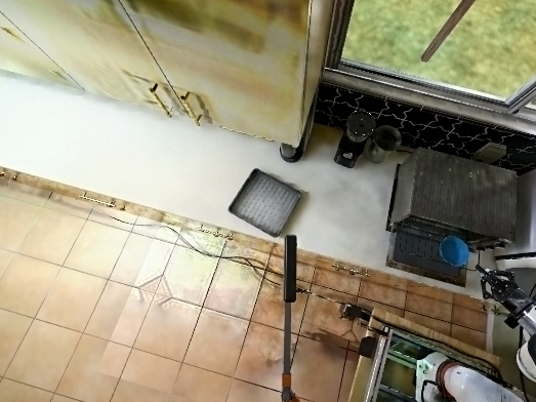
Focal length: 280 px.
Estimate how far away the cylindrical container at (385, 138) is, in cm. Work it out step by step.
Actual size ≈ 19.4 cm
Edge pixels: (367, 157), (395, 128)
Apparent size = √((395 − 367)² + (157 − 128)²) = 40 px
Distance from the camera = focal length × actual size ÷ apparent size = 280 × 19.4 ÷ 40 = 135.8 cm
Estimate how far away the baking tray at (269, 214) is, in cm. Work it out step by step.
Actual size ≈ 26.5 cm
Edge pixels: (240, 188), (290, 216)
Apparent size = √((290 − 240)² + (216 − 188)²) = 57 px
Distance from the camera = focal length × actual size ÷ apparent size = 280 × 26.5 ÷ 57 = 130.2 cm
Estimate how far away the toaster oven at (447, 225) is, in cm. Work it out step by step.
Actual size ≈ 52.8 cm
Edge pixels: (434, 279), (465, 158)
Apparent size = √((465 − 434)² + (279 − 158)²) = 125 px
Distance from the camera = focal length × actual size ÷ apparent size = 280 × 52.8 ÷ 125 = 118.3 cm
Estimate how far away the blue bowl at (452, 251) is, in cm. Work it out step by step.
Actual size ≈ 11.1 cm
Edge pixels: (448, 263), (460, 239)
Apparent size = √((460 − 448)² + (263 − 239)²) = 27 px
Distance from the camera = focal length × actual size ÷ apparent size = 280 × 11.1 ÷ 27 = 115.1 cm
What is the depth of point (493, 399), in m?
0.868
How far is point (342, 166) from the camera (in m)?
1.411
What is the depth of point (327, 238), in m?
1.294
